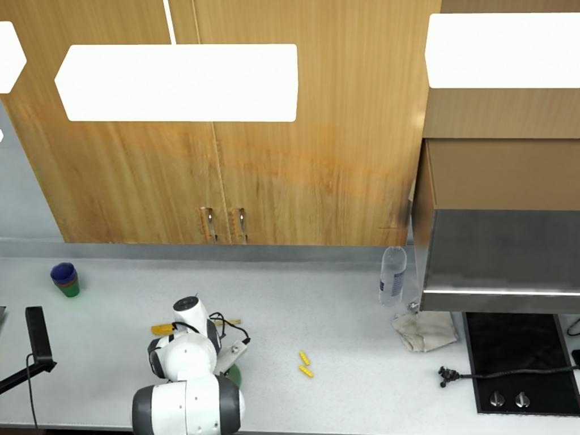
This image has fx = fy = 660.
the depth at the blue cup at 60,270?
2.21 m
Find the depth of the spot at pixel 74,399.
1.98 m
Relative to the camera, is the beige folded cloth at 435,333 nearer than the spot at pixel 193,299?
No
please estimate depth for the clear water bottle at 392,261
1.99 m
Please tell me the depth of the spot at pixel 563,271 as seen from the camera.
1.36 m
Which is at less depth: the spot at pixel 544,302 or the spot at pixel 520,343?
The spot at pixel 544,302
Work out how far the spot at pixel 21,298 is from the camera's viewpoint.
2.24 m
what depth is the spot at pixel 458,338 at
2.07 m
